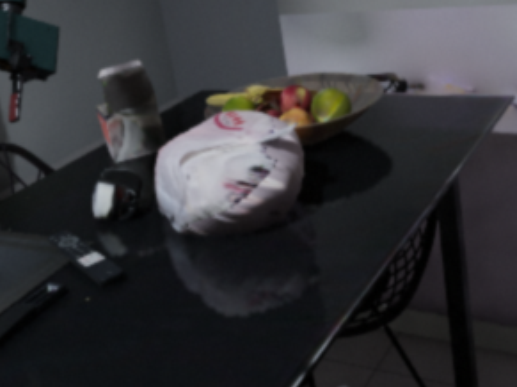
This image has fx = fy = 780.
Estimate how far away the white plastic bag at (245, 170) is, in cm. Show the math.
Actual size ~ 23.6 cm
Edges: (154, 177), (303, 167)
Apparent size = sqrt((303 - 154)**2 + (177 - 167)**2) = 149 px
Distance from the camera = focal length * actual size / apparent size = 780 * 23.6 / 149 = 123.5 cm
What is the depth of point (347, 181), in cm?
130.0
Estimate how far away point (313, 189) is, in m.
1.293
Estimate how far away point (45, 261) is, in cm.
118.3
